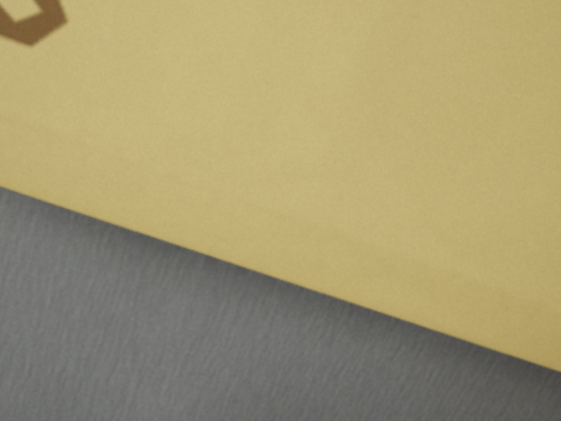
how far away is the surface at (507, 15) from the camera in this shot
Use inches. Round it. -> 4 inches
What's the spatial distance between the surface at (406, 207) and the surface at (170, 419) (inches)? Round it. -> 3 inches
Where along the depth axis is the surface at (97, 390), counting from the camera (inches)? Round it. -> 6 inches
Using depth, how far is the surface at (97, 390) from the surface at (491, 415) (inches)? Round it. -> 3 inches
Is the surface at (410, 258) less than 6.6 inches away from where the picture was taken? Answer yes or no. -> yes
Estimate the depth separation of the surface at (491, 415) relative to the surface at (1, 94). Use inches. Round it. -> 2 inches
